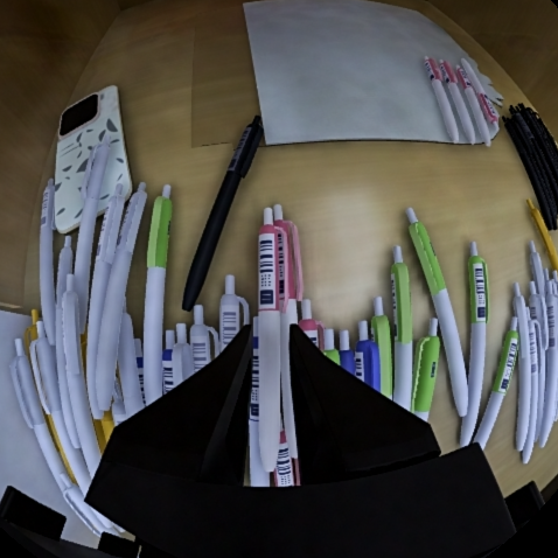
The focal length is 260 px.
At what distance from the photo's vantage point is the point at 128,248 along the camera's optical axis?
0.130m

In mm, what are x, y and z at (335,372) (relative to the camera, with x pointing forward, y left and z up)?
(65, -15, -25)

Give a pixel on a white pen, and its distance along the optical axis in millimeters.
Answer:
(266,399), 119 millimeters

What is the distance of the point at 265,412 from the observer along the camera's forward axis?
0.388ft

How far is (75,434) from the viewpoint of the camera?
102 mm

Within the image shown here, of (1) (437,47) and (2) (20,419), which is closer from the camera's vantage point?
(2) (20,419)

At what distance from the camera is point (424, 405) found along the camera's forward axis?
0.420ft

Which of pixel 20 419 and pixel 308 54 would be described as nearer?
pixel 20 419

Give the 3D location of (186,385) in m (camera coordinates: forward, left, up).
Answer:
(0.057, 0.022, -0.026)

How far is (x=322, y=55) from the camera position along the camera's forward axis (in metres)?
0.190

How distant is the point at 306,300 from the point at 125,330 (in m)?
0.099

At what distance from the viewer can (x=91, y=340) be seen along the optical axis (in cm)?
11.1

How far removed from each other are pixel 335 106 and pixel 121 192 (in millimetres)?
174

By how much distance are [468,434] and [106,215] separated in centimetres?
27.3

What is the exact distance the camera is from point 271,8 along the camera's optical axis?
0.215m

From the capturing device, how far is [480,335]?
137 mm

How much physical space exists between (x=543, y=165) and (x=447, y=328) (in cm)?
24.7

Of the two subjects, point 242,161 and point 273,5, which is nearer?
point 242,161
